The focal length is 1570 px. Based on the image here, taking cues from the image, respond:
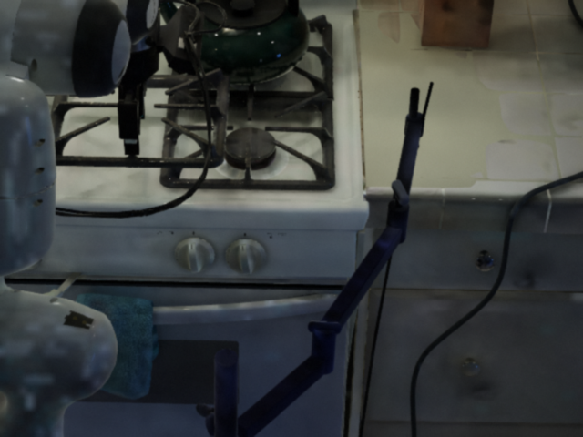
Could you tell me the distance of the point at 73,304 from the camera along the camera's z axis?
1692 mm

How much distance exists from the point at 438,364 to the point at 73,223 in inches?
26.11

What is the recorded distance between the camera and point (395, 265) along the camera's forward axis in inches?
95.19

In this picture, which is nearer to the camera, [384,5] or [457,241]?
[457,241]

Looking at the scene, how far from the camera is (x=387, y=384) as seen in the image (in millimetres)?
2592

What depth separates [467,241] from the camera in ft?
7.825

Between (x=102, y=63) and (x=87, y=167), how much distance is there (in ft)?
2.482

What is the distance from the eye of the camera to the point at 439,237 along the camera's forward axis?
7.807 feet

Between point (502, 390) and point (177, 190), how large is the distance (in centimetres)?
67.6

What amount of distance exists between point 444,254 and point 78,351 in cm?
88.2

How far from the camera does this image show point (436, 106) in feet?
8.091

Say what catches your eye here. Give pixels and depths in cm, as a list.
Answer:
- stove knob (193,253): 227.9 cm
- stove grate (57,110): 232.4 cm

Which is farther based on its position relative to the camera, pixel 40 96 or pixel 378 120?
pixel 378 120

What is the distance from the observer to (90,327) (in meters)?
1.666

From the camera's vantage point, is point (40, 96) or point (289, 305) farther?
point (289, 305)

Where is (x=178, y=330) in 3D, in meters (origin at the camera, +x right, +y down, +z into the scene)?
(-0.173, 0.173, 2.411)

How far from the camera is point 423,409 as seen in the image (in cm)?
263.0

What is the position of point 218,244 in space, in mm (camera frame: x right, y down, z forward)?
(-108, 38, 2301)
